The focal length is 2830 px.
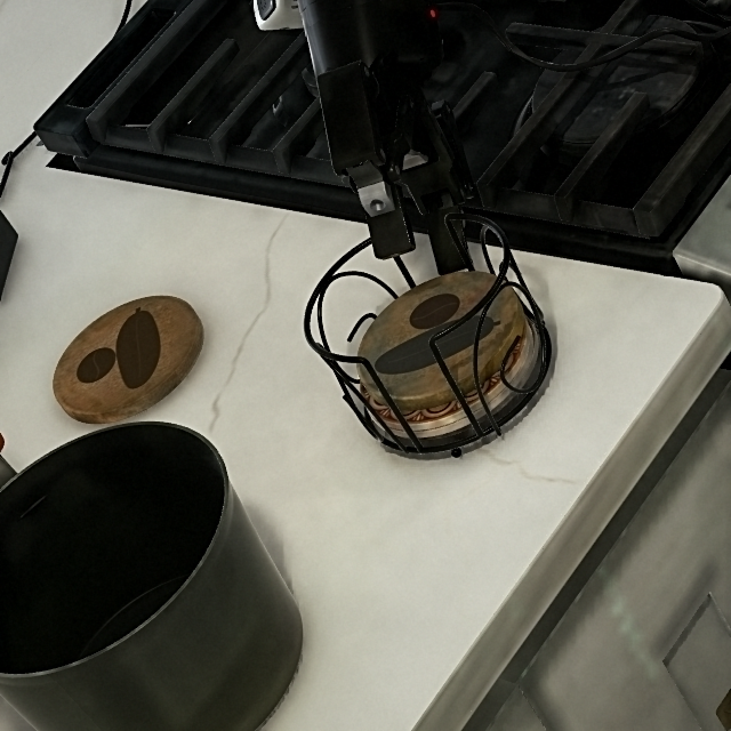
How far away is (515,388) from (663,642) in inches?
6.90

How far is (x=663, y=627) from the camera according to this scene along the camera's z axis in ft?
5.196

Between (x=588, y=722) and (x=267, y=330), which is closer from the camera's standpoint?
(x=588, y=722)

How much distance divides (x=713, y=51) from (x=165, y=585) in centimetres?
47.0

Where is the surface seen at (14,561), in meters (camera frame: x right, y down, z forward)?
(-0.189, 0.105, 1.525)

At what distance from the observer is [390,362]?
1.568m

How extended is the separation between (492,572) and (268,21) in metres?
0.381

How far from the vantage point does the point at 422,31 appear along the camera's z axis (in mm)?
1577

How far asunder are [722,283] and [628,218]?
69 millimetres

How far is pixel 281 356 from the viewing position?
66.24 inches

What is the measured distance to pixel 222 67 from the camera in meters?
1.891

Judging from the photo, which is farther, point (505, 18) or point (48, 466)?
point (505, 18)

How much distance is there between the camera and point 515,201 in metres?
1.653

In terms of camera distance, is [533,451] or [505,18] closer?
[533,451]

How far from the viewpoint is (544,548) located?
146.9cm

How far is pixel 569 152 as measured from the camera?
67.14 inches

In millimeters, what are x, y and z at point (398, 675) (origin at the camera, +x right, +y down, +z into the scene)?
(17, 159, 1448)
